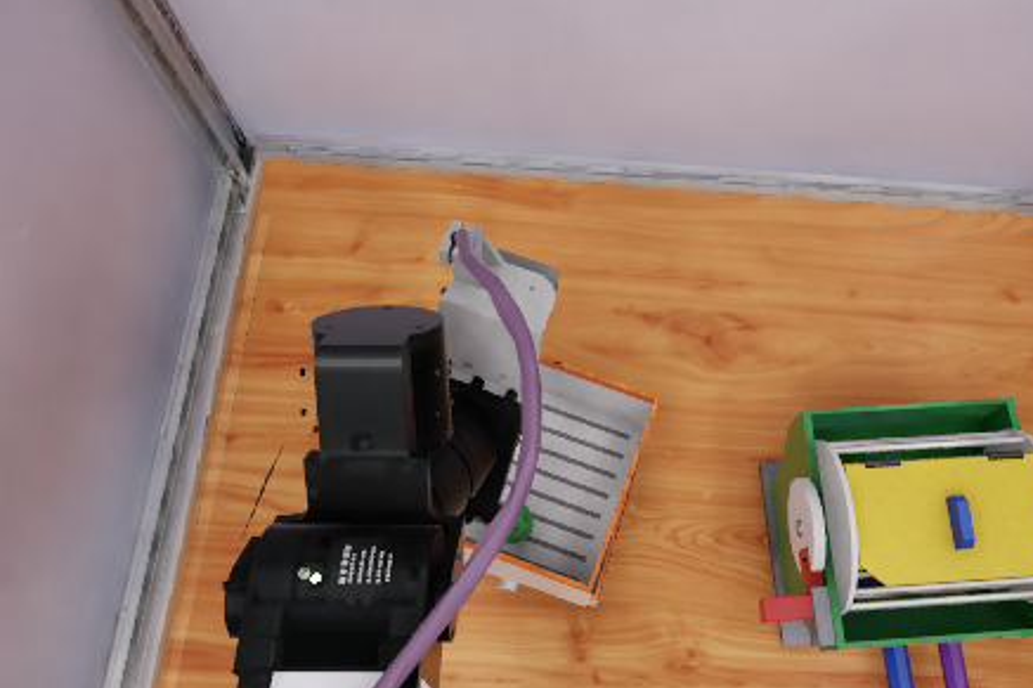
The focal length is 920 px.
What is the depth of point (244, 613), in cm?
33.6
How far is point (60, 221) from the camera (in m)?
0.654
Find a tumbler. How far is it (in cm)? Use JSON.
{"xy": [937, 526], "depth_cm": 60.1}
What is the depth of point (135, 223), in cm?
76.2
